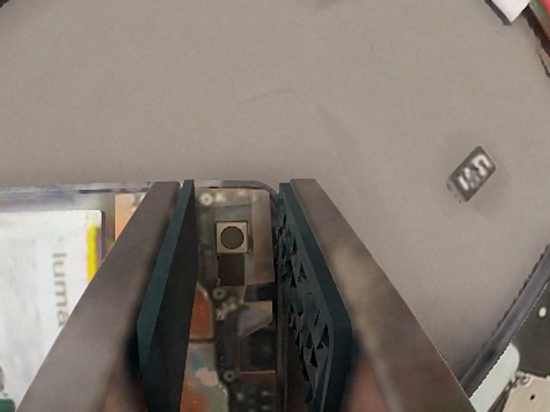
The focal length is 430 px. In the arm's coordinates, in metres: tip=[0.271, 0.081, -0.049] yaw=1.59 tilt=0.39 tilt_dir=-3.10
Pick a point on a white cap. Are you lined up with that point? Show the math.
White cap: at (507, 0)
Spot straight below the gripper: (235, 222)
Error right in the picture ≈ 0.089 m
Error up in the picture ≈ 0.070 m
Picture right, in the arm's axes = (cos(yaw), sin(yaw)) = (cos(1.59), sin(1.59)) = (-0.019, 1.000)
Picture up, in the arm's axes = (-sin(yaw), cos(yaw)) = (-1.000, -0.019)
Move = error right × picture right + error up × picture up = 0.089 × (-0.019, 1.000) + 0.070 × (-1.000, -0.019) = (-0.072, 0.088) m
New position = tip + move = (0.271, 0.081) + (-0.072, 0.088) = (0.199, 0.169) m
Length of the move = √((-0.072)² + 0.088²) = 0.114 m
Lined up (within 0.02 m)? 0.114 ≥ 0.02, so no
